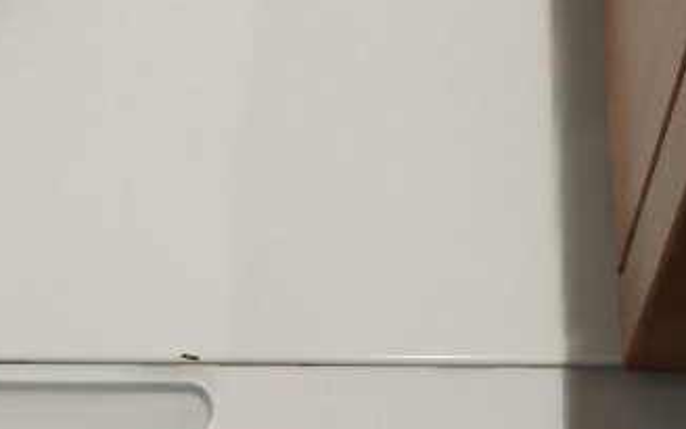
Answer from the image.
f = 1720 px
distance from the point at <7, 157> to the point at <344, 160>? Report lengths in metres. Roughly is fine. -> Approximately 0.06 metres
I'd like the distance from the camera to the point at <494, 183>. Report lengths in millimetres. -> Approximately 308 millimetres
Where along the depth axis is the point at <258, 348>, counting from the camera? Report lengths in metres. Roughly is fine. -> Approximately 0.29 metres
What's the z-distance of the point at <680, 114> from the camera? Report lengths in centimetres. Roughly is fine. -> Approximately 24 centimetres
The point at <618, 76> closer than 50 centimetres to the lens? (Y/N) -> Y
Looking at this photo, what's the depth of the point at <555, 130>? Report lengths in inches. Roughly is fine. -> Approximately 12 inches
